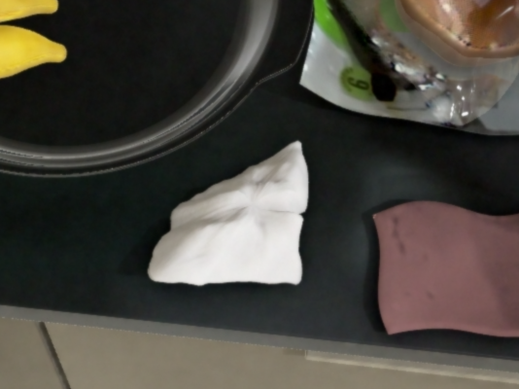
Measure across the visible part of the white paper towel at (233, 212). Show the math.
Actual size ≈ 8.2 cm
Opposite edges: (172, 212), (302, 212)
Size in the image = 302 - 172 = 130 px
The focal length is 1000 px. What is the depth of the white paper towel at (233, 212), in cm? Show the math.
Distance = focal length × actual size / size in the image = 1000 × 8.2 / 130 = 63.1 cm
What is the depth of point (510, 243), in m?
0.633
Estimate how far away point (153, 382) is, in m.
0.788
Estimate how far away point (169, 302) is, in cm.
61.4
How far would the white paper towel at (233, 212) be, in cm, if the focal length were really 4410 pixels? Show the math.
Distance = focal length × actual size / size in the image = 4410 × 8.2 / 130 = 278.2 cm
